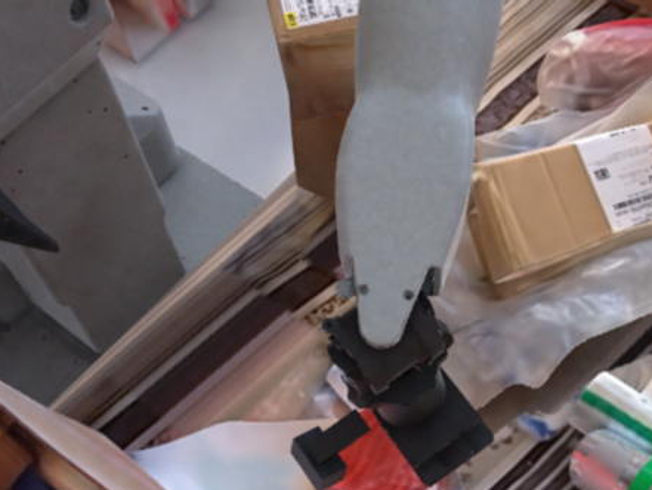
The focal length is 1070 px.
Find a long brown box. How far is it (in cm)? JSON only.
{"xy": [558, 206], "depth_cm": 103.4}
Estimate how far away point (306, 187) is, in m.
1.249
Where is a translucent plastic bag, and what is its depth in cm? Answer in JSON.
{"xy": [587, 68], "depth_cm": 118.7}
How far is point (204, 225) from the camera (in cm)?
152.5
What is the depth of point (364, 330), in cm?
69.4
